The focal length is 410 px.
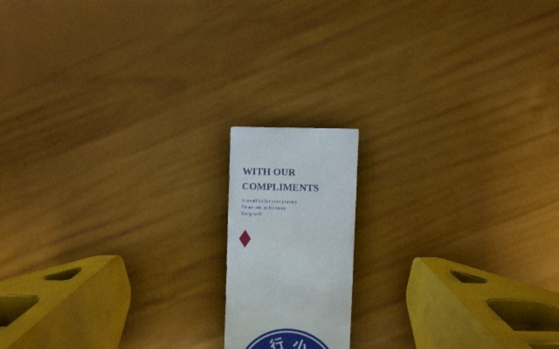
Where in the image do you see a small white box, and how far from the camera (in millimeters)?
(314, 297), 94 millimeters

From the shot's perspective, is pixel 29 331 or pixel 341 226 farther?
pixel 341 226

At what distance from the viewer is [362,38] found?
107 millimetres

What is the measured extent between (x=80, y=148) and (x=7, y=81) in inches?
1.03

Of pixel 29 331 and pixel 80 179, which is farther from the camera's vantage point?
pixel 80 179

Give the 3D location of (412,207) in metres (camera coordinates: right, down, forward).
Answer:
(0.035, 0.009, 0.108)

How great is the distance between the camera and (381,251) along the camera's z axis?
0.11 m

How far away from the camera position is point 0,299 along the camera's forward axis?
0.07 meters

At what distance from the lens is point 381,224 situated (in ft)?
0.35

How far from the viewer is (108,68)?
109 mm

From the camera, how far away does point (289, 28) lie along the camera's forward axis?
0.11 m

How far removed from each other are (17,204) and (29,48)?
0.04 metres

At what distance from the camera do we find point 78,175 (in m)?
0.11

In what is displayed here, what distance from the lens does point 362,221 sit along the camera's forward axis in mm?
108

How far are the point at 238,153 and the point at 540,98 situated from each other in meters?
0.08

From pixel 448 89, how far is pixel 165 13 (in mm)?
76

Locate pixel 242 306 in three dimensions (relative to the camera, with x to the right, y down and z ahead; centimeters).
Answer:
(-0.9, 3.0, 9.5)

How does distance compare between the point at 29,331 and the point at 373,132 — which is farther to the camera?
the point at 373,132
